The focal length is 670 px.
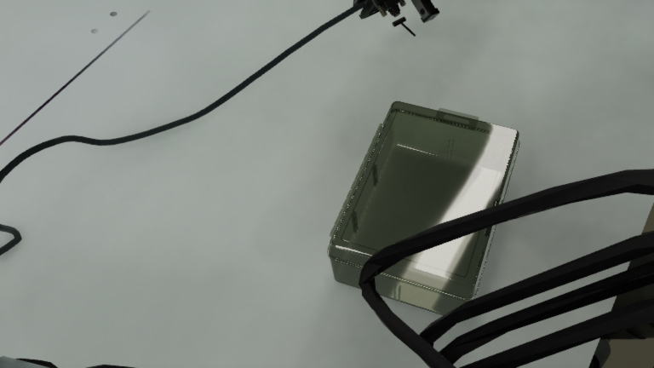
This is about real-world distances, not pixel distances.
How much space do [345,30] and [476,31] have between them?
142 mm

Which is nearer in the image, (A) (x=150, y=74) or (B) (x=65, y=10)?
(A) (x=150, y=74)

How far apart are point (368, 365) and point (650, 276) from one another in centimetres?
35.5

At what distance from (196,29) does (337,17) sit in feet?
0.638

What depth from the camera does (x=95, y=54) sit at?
0.736 metres

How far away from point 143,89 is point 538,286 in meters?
0.577

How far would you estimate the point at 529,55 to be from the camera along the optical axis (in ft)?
2.286

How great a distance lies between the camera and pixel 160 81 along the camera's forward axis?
0.706 m

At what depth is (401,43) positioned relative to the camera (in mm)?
719

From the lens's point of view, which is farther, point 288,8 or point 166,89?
point 288,8

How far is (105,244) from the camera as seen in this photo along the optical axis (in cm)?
58.7

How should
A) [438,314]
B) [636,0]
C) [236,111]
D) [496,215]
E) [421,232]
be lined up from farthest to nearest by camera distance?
[636,0] → [236,111] → [438,314] → [421,232] → [496,215]

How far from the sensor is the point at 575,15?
0.730 meters

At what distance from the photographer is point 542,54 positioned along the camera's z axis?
0.697m

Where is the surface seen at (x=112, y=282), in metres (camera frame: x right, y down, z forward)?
(-0.180, 0.083, 0.564)

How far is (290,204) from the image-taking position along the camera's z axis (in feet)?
1.973

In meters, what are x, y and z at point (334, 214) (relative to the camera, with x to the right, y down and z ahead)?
(0.006, 0.027, 0.593)

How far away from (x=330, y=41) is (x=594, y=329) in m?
0.584

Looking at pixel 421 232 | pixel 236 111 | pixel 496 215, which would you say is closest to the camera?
pixel 496 215

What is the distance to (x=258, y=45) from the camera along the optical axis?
730 mm

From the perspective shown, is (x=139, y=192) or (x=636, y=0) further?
(x=636, y=0)

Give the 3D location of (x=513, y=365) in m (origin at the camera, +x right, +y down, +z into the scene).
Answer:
(0.056, 0.055, 0.203)

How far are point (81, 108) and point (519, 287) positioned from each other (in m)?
0.586
